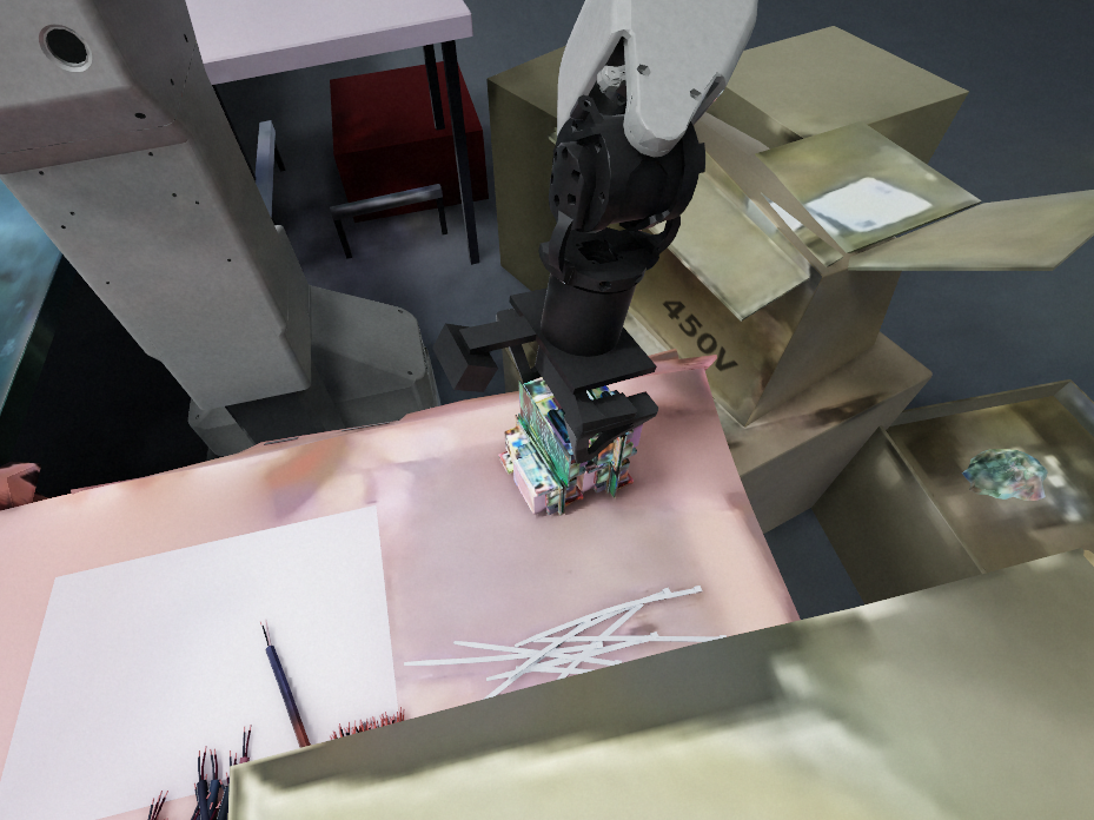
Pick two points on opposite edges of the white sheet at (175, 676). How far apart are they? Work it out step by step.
Actual size ~ 29.6 cm
Edge pixels: (19, 712), (389, 627)
Size in pixels = sqrt((389 - 19)**2 + (712 - 627)**2) = 380 px
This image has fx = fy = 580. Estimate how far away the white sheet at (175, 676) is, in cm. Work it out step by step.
Depth = focal length * actual size / size in pixels = 580 * 29.6 / 380 = 45.2 cm
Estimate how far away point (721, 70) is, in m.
0.305
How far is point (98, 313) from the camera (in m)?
1.879
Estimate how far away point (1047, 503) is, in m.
0.981
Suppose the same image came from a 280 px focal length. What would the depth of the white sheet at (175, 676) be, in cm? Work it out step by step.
Depth = focal length * actual size / size in pixels = 280 * 29.6 / 380 = 21.8 cm
